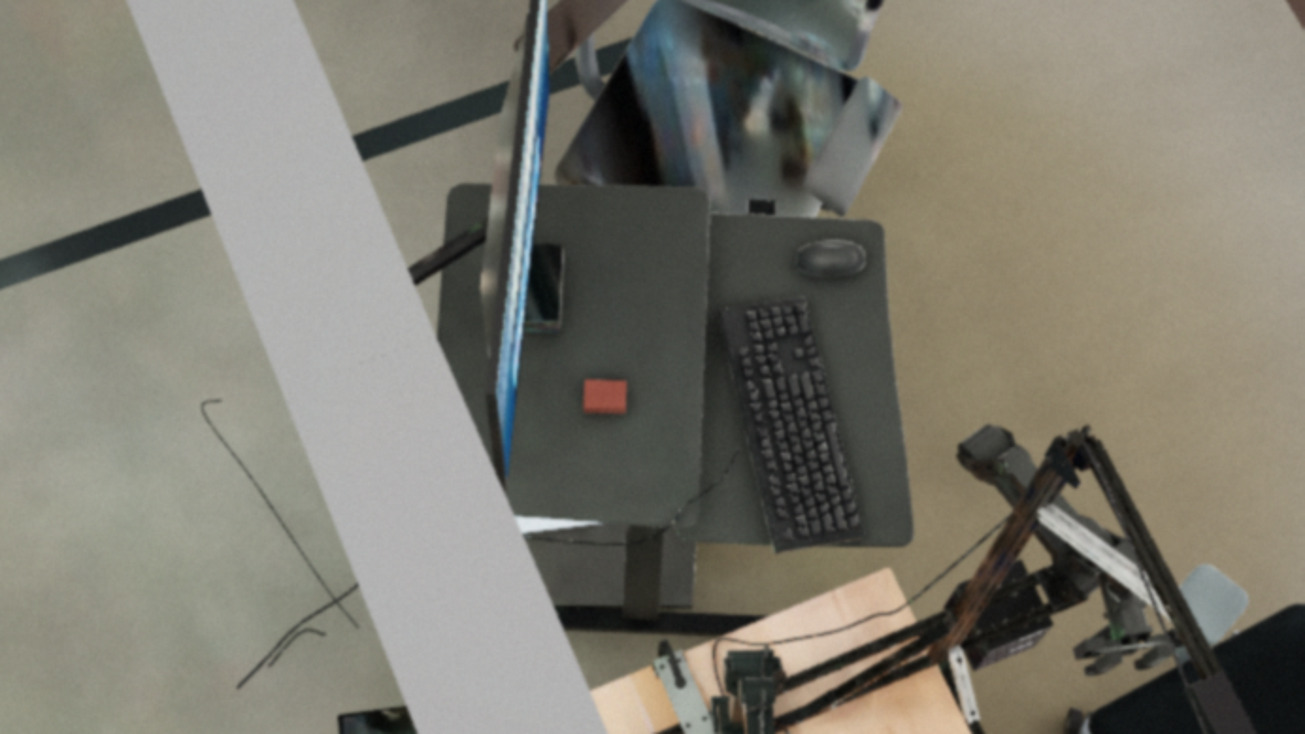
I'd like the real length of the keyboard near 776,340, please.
about 1.4 ft
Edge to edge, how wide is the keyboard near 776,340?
about 0.5 ft
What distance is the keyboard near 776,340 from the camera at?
about 11.3 ft
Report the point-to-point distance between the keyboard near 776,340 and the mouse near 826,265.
about 0.5 ft
